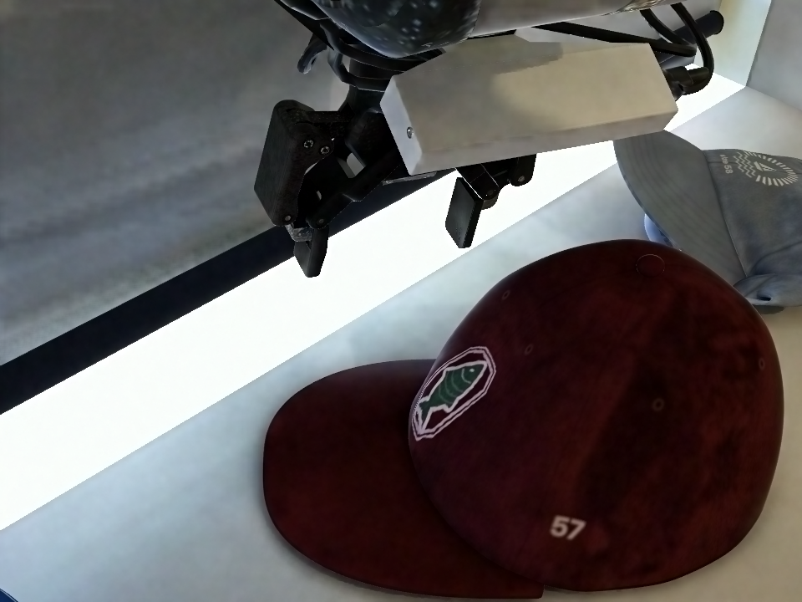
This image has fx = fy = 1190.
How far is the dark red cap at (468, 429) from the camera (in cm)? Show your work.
Real span ≈ 27.6 cm
Edges: (263, 452), (783, 396)
Span in the image = √((783 − 263)² + (452 − 396)²) = 523 px
Distance from the camera = focal length × real span ÷ span in the image = 1190 × 27.6 ÷ 523 = 62.8 cm
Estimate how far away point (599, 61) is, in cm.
52.9
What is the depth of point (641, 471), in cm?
58.8
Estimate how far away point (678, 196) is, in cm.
82.1
